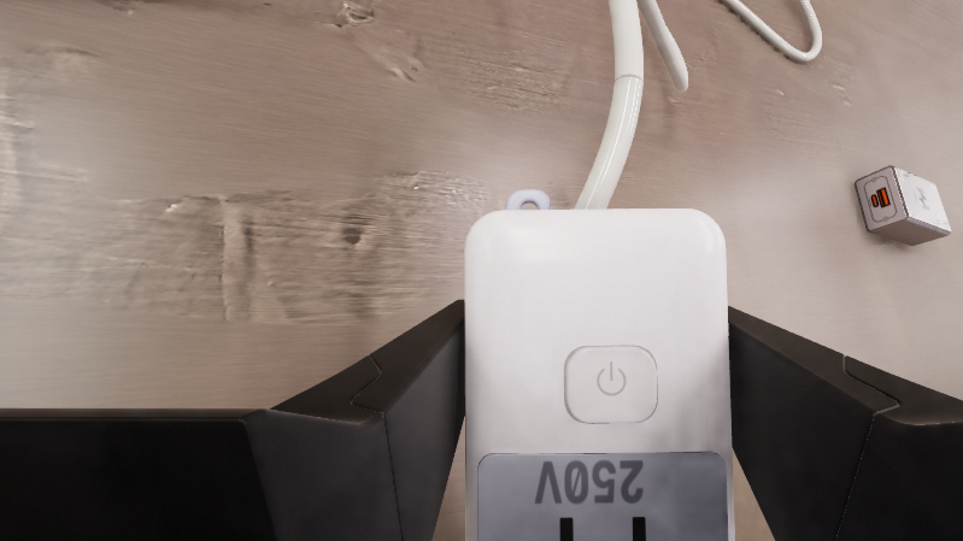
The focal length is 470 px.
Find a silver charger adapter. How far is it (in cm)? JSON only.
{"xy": [909, 215], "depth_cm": 30.4}
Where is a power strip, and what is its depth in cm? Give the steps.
Position in the image: (638, 337)
Endpoints: (465, 412), (730, 411)
Span in the image = √((730 − 465)² + (412 − 411)²) = 265 px
Physical span ≈ 4.8 cm
Distance from the camera = focal length × physical span ÷ span in the image = 470 × 4.8 ÷ 265 = 8.5 cm
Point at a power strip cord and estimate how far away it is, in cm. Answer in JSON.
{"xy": [623, 1], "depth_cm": 11.2}
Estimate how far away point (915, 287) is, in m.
0.33
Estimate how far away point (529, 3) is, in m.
0.25
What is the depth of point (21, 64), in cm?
14.1
